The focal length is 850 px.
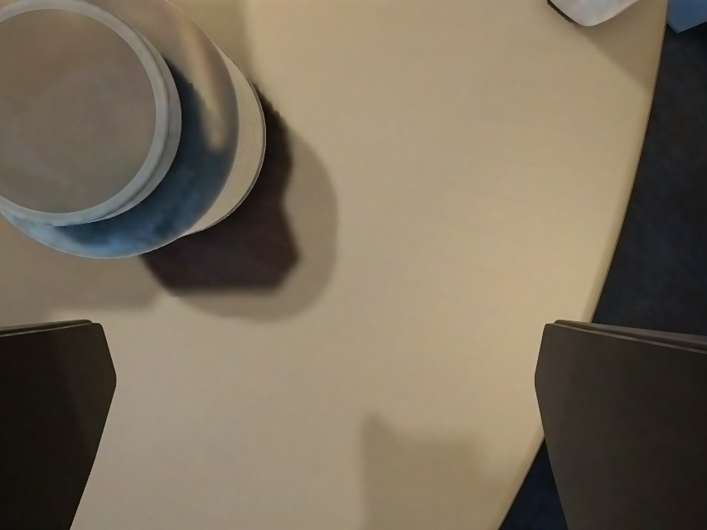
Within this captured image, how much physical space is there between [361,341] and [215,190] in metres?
0.089

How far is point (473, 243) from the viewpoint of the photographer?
24.6 centimetres

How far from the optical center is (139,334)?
9.76 inches

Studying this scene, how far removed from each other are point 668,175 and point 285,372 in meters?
1.191

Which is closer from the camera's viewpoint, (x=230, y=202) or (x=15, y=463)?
(x=15, y=463)

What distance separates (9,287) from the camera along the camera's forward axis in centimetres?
24.6

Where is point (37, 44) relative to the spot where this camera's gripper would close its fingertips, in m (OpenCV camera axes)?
(-0.050, -0.049, 0.031)

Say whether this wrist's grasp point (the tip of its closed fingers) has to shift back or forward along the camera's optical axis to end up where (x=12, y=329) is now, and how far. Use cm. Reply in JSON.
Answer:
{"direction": "back", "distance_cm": 2.8}

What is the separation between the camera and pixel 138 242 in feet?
0.568

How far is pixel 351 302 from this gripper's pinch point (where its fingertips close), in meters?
0.133

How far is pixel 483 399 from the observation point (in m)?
0.251

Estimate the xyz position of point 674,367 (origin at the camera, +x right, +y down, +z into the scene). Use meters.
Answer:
(0.026, 0.008, 0.068)

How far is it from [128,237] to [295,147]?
0.267 feet

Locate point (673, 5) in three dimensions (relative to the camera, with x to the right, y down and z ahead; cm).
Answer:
(46.4, -37.7, 122.9)

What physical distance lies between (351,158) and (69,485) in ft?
0.515

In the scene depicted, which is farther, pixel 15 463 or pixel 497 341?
pixel 497 341

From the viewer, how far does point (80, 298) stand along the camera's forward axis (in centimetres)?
24.6

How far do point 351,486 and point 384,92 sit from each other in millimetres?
116

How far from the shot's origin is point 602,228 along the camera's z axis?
246 mm

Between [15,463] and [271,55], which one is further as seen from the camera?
[271,55]

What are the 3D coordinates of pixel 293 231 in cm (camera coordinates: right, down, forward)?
(-1.7, -1.0, 24.5)

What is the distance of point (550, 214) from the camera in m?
0.245

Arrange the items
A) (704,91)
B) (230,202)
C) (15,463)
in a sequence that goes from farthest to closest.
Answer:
(704,91) > (230,202) > (15,463)

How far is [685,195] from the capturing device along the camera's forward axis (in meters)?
1.317

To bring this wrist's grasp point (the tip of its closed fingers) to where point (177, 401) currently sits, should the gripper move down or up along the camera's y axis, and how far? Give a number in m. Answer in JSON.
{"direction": "down", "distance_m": 0.029}

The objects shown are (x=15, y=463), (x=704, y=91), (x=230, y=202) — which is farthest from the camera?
(x=704, y=91)

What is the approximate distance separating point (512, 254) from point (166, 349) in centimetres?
10.5
